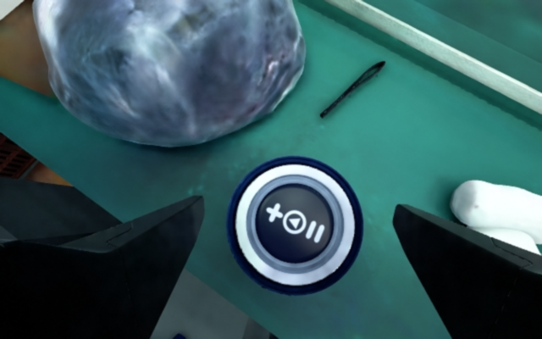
left shift needed to align gripper with the spot at pixel (384, 243)? True or false?

false

How far ahead along the tool axis is the spot at pixel (109, 120) from the TCP (inches)? A rough figure will do.

4 inches

How far are the tips of the gripper jaws from the spot at pixel (379, 296) (inches)? A rough figure will do.

7 inches

How far past the fingertips, in the pointing direction, is the spot at pixel (384, 243) (inches)? A rough figure will do.

4 inches

sideways move needed to align with the spot at pixel (109, 120) (inches)? A rough figure will do.

6 inches left

